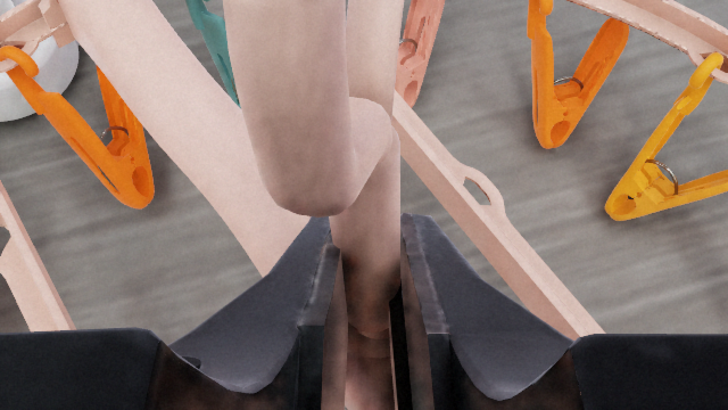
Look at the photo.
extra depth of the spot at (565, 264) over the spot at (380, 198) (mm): 207
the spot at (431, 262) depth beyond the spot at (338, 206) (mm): 43
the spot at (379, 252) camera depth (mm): 116
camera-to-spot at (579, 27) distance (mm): 362
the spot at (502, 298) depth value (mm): 100
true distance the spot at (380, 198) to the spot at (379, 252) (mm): 14
